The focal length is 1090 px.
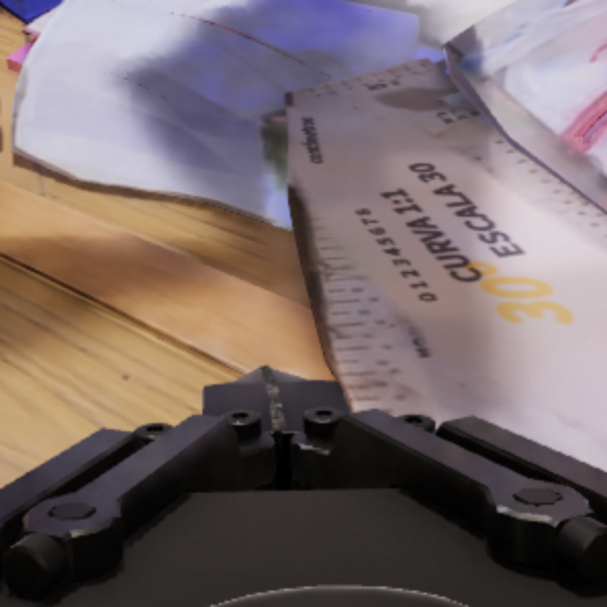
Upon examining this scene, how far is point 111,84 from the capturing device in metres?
0.623

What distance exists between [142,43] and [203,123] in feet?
0.285

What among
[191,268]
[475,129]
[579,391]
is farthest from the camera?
[475,129]

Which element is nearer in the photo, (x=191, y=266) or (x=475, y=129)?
(x=191, y=266)

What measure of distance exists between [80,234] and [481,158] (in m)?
0.214

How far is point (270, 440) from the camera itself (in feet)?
0.537

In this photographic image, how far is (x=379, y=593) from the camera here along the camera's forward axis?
0.092m

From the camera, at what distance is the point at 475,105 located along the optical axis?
622 mm

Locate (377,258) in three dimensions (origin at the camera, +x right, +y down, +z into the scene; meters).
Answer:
(0.034, -0.021, 0.519)

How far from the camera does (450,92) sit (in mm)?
636

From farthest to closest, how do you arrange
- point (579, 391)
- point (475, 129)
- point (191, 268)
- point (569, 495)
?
point (475, 129) > point (191, 268) > point (579, 391) > point (569, 495)

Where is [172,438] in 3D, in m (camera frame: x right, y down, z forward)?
(-0.017, 0.018, 0.145)

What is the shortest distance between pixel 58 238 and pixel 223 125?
12.9cm

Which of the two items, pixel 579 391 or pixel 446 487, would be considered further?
pixel 579 391

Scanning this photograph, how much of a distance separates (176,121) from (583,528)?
51.6 centimetres

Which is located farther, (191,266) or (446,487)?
(191,266)

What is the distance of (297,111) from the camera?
2.029 ft

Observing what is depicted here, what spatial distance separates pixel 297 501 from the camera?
0.460 ft

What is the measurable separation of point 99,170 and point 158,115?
5.5 centimetres

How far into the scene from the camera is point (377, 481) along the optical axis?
0.486ft

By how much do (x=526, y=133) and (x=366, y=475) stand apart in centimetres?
46.3

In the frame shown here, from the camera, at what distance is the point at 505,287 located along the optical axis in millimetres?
505

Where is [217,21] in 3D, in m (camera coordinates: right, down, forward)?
(-0.054, -0.177, 0.678)
